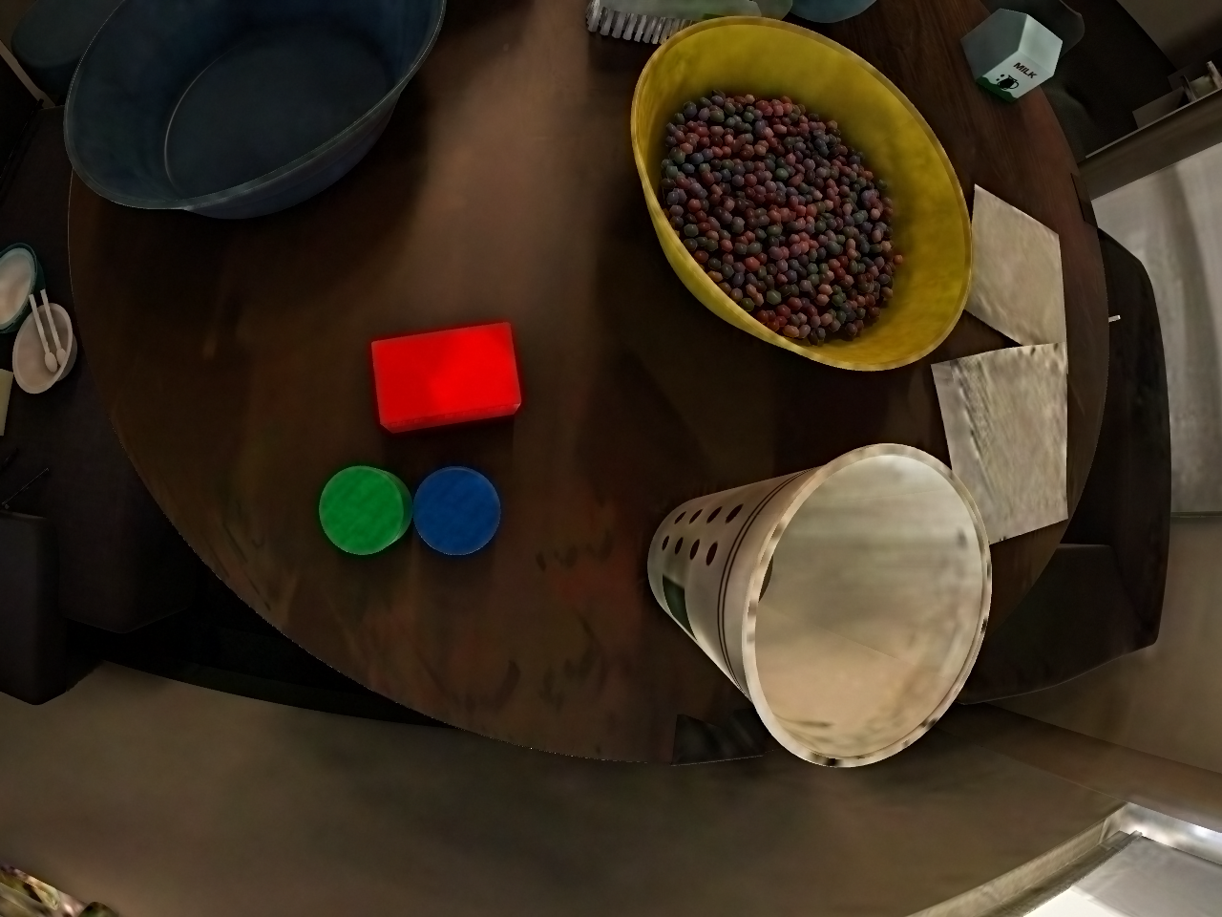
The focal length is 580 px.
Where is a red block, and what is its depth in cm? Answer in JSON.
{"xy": [454, 380], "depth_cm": 20.1}
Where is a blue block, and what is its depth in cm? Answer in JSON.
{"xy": [443, 501], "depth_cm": 19.4}
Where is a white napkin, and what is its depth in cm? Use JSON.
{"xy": [1017, 441], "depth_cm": 31.2}
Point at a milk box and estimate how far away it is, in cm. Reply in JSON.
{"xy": [1005, 55], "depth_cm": 30.2}
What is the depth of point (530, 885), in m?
0.603
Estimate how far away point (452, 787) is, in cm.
84.6
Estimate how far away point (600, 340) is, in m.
0.248
